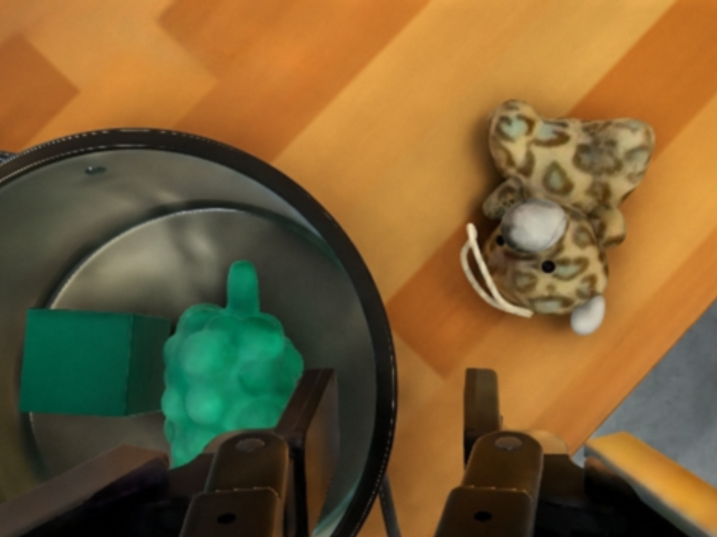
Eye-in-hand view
**How much more must the gripper move forward for its fingers to be level with the green cube?**
In the pointing direction, the distance still to close between the jaws and the green cube is 4.2 centimeters.

**How much more must the gripper move forward for its fingers to be level with pixel x=544, y=322?**
In the pointing direction, the distance still to close between the jaws and pixel x=544, y=322 is 7.8 centimeters.

**How much more must the gripper move forward for its fingers to be level with pixel x=113, y=228?**
In the pointing direction, the distance still to close between the jaws and pixel x=113, y=228 is 8.3 centimeters.

**You're looking through the wrist camera. How would you move to aim straight at pixel x=113, y=228?**
Depth aside, aligning with pixel x=113, y=228 needs a move of 9.8 centimeters left and 2.7 centimeters up.

**Need the left-right offset of the green cube wrt the fingertips.**
Taken left-right from the claw, the green cube is located 8.2 centimeters left.

